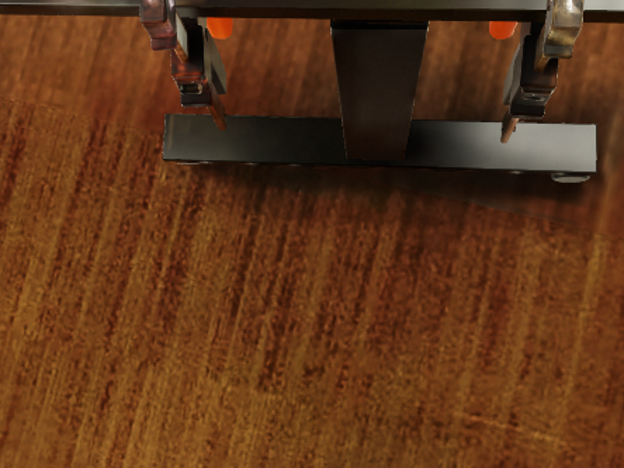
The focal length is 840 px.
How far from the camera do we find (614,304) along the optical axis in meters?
1.220

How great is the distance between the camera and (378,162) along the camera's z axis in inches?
46.57

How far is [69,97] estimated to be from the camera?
1323 mm

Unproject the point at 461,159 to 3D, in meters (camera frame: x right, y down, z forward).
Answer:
(0.204, -0.102, 1.176)

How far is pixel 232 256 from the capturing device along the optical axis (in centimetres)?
127.1

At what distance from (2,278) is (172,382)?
317 millimetres

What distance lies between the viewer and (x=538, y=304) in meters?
1.228

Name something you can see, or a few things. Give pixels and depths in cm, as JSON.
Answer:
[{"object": "clamp", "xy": [523, 82], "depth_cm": 48.7}]

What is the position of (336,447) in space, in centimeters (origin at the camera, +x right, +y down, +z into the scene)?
(3.4, 31.0, 122.4)

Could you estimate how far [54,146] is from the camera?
4.313ft

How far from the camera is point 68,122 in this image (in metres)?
1.318

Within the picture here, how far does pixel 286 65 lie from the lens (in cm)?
130.1
